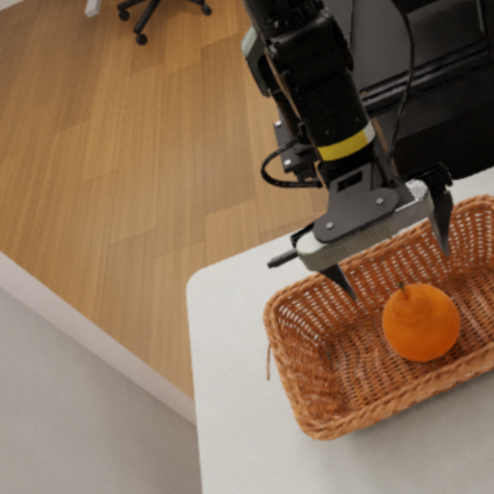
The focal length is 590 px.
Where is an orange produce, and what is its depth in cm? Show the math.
Pixel: (425, 314)
Endpoints: (385, 305), (456, 340)
Size in pixels = √((456 − 385)² + (340 − 305)²) = 79 px
True size ≈ 8.2 cm
Distance from the camera = focal length × true size / size in pixels = 590 × 8.2 / 79 = 61.2 cm
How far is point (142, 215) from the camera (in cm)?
219.0
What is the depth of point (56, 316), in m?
0.981
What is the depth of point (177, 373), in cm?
170.2
